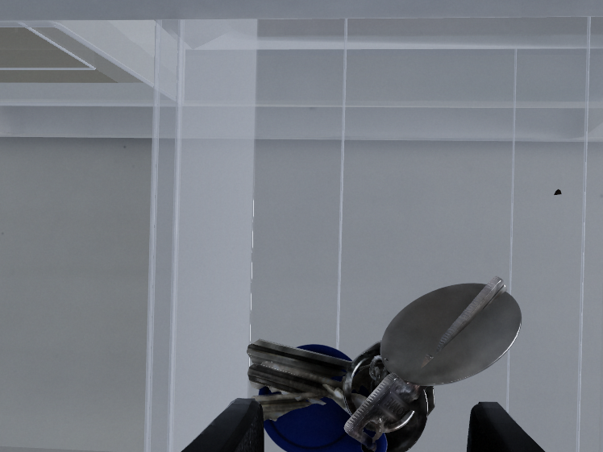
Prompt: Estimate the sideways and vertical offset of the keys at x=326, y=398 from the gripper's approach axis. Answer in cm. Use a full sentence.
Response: The in-plane displacement from the gripper axis to the keys at x=326, y=398 amounts to 1.2 centimeters left and 1.9 centimeters down.

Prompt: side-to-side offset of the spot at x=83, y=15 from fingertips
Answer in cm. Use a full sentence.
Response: The arm's lateral step to align the jaws with the spot at x=83, y=15 is 5.7 centimeters left.

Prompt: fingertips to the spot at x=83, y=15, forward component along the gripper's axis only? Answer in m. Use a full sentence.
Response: The gripper's remaining advance to be level with the spot at x=83, y=15 is 0.027 meters.

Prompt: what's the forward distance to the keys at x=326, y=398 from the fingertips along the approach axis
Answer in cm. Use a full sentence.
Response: The remaining forward travel before the fingers are even with the keys at x=326, y=398 is 4.5 centimeters.

